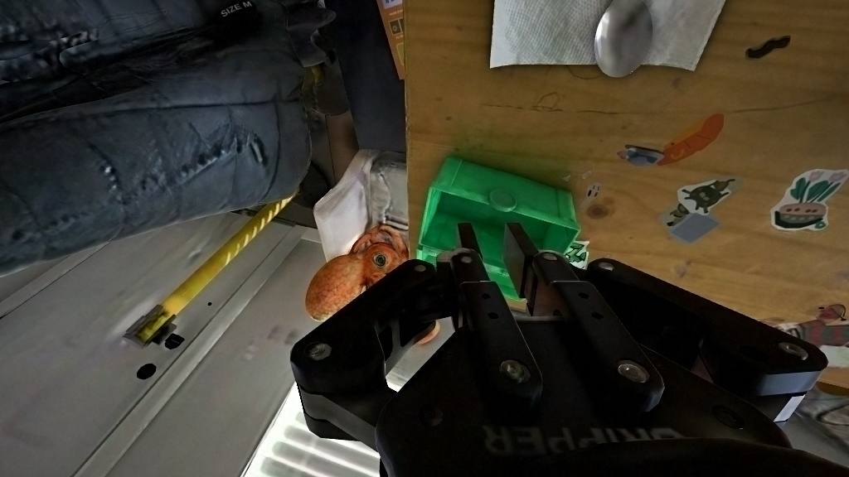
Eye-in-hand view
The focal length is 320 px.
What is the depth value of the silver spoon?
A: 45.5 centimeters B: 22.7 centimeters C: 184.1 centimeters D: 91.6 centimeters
B
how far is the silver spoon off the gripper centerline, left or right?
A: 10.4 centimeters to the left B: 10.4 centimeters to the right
B
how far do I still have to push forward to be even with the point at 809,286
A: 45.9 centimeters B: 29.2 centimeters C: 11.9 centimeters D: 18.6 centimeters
C
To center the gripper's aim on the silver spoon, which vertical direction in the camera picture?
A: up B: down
A
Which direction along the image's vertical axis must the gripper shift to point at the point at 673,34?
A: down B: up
B
